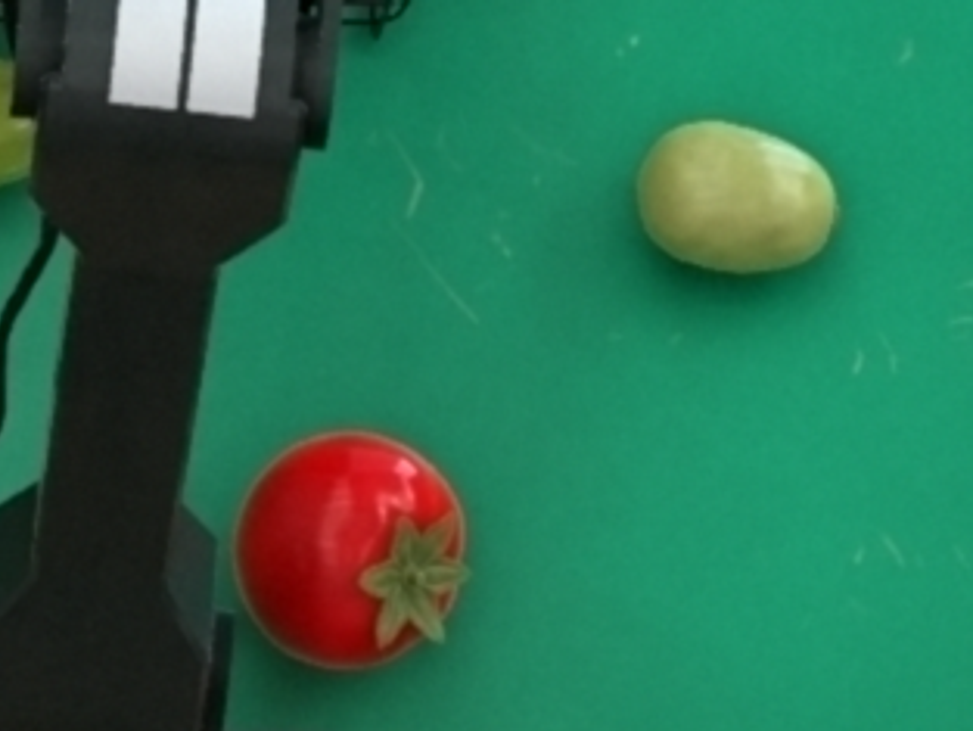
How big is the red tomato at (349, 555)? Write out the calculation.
Real size ≈ 7.0 cm
Edge pixels: (326, 436), (371, 664)
Size in the image = √((371 − 326)² + (664 − 436)²) = 232 px
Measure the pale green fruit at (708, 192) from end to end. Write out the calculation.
Real size ≈ 6.2 cm
Edge pixels: (640, 173), (832, 228)
Size in the image = √((832 − 640)² + (228 − 173)²) = 200 px
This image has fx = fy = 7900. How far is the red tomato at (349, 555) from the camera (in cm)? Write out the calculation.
Depth = focal length × real size / size in the image = 7900 × 7.0 / 232 = 238.4 cm
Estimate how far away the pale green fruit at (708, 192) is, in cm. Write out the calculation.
Depth = focal length × real size / size in the image = 7900 × 6.2 / 200 = 244.9 cm
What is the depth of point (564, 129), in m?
2.484
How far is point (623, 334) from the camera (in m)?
2.460
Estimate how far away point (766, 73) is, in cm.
249.7
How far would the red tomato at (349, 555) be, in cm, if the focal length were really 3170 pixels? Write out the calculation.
Depth = focal length × real size / size in the image = 3170 × 7.0 / 232 = 95.6 cm
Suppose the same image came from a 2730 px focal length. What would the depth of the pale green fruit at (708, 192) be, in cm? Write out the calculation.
Depth = focal length × real size / size in the image = 2730 × 6.2 / 200 = 84.6 cm
